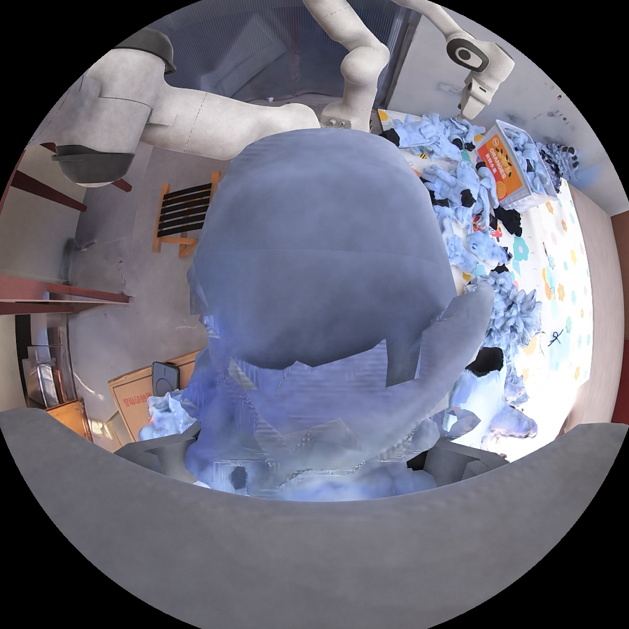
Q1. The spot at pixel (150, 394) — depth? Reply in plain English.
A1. I'd estimate 16.2 inches.

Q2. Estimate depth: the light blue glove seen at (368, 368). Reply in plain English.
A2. It's roughly 1.2 inches from the lens.

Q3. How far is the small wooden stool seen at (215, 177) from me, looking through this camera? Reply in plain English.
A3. 27.0 inches from the camera.

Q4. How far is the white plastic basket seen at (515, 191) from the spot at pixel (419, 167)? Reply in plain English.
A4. Straight line: 21.9 inches.

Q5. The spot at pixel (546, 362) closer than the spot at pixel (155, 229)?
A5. no

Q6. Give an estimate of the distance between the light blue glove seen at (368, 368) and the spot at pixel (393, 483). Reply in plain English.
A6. I'd say 2.4 inches.

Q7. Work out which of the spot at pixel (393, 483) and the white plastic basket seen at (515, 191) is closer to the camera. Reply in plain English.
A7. the spot at pixel (393, 483)

